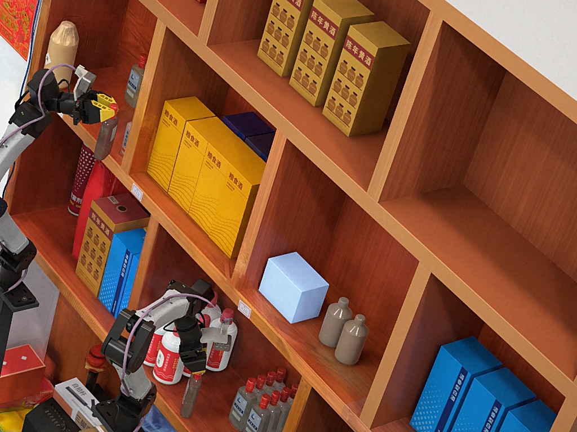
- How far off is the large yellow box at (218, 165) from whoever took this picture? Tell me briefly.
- I'd estimate 3.82 m.
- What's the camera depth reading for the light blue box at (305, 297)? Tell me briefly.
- The light blue box at (305, 297) sits about 3.66 m away.
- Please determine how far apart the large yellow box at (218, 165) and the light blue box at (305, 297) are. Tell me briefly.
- Roughly 0.41 m.
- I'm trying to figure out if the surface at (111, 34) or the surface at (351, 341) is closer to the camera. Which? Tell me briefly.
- Pretty sure it's the surface at (351, 341).
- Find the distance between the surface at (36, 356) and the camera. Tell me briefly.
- Roughly 4.97 m from the viewpoint.
